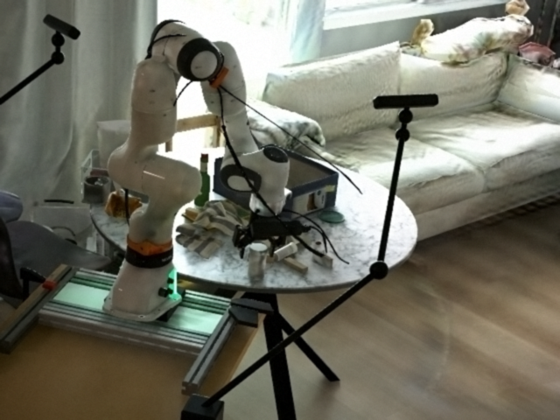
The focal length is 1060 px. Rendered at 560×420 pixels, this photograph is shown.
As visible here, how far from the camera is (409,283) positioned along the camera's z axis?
4.630m

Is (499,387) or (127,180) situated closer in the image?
(127,180)

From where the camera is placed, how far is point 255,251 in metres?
2.899

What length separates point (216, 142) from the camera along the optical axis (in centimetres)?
465.3

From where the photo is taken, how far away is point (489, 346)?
13.802 ft

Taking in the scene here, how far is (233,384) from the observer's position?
2367mm

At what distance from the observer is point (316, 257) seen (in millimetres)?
3082

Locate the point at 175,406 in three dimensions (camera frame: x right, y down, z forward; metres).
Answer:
(-0.239, 0.448, 2.409)

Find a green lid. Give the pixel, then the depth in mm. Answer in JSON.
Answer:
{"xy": [331, 215], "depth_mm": 3374}

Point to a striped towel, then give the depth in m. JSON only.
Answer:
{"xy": [231, 219], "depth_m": 3.108}

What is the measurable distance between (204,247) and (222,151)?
2.643 feet

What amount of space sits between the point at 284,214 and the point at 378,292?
1344 mm

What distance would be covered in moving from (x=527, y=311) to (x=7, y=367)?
2632 millimetres

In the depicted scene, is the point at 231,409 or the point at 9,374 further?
the point at 231,409

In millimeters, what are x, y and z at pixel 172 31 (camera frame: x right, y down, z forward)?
(-252, -419, 2484)

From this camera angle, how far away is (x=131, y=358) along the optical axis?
8.435 ft

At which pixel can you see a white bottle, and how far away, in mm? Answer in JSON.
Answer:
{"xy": [257, 269], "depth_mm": 2923}

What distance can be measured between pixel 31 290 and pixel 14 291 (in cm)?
10.5

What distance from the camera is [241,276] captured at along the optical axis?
116.29 inches

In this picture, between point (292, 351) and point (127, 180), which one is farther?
point (292, 351)
